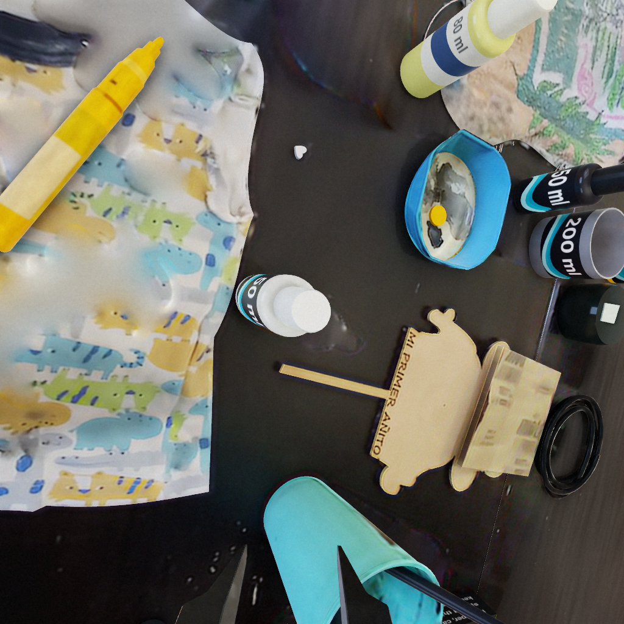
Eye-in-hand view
Where along the depth axis is the wooden sign seen at column 434, row 404, counting from the camera? From the viewpoint of this photo, the wooden sign seen at column 434, row 404 is 315 millimetres away.
is the yellow marker seen at column 110, row 101 further away than 400 millimetres from cam
Reply YES or NO. NO
From the camera, how far is the pale yellow bottle seen at column 453, row 41? The camera sees the pale yellow bottle seen at column 453, row 41 at a depth of 224 millimetres.
What's the distance from my viewpoint to the small bottle seen at column 259, row 302? The estimated depth of the small bottle seen at column 259, row 302 from the camera is 185 millimetres.
What's the distance to the open grey tub seen at column 573, row 234 from the camera position? The open grey tub seen at column 573, row 234 lies at roughly 314 millimetres from the camera.
